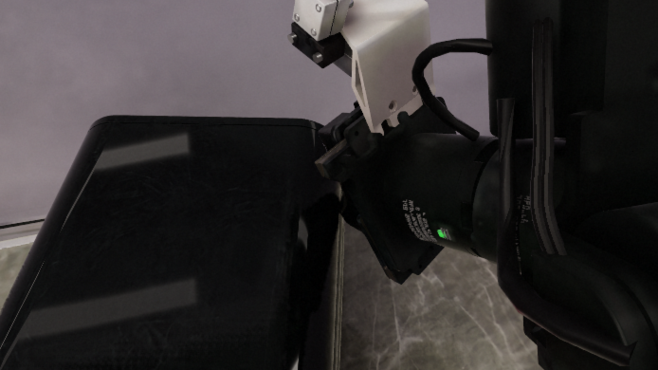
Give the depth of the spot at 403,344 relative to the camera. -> The camera sees the spot at 403,344 at a depth of 41.4 centimetres.
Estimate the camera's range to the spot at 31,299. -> In this image, the depth of the spot at 31,299 is roughly 25.5 centimetres.
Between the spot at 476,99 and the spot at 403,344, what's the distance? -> The actual distance between the spot at 476,99 and the spot at 403,344 is close to 26.4 centimetres.
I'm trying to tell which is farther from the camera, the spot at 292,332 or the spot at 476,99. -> For the spot at 292,332 versus the spot at 476,99, the deeper object is the spot at 476,99.
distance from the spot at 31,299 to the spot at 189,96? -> In the real scene, the spot at 31,299 and the spot at 189,96 are separated by 20.9 centimetres, point to point.
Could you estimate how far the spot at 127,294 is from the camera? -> Seen from the camera, the spot at 127,294 lies at a depth of 25.5 centimetres.
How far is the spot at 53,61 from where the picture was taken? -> Judging by eye, the spot at 53,61 is 35.4 centimetres from the camera.
